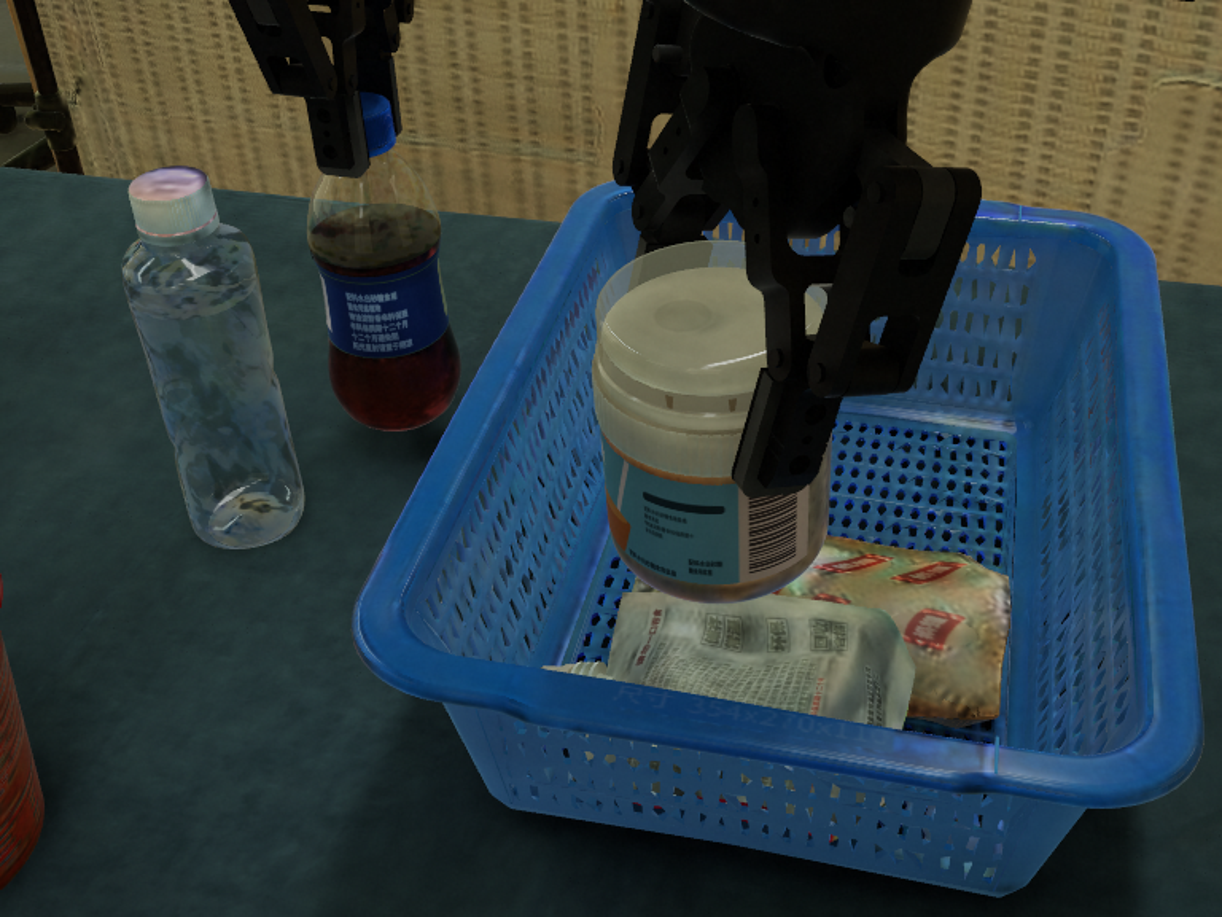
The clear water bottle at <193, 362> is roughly 5 centimetres across.
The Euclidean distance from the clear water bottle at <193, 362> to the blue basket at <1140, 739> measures 39 centimetres.
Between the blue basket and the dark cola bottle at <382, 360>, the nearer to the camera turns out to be the blue basket.
